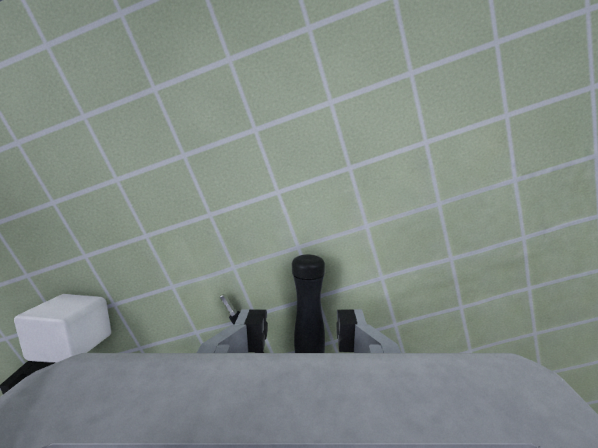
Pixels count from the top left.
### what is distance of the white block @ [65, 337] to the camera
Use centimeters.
17.7 cm

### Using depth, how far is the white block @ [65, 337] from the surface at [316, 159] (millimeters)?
189 mm

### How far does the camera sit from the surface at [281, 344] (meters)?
0.206 m

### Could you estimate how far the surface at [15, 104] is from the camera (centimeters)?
17.1 cm

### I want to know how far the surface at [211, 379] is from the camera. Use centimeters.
10.2 cm

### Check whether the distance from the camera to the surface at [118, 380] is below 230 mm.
Yes

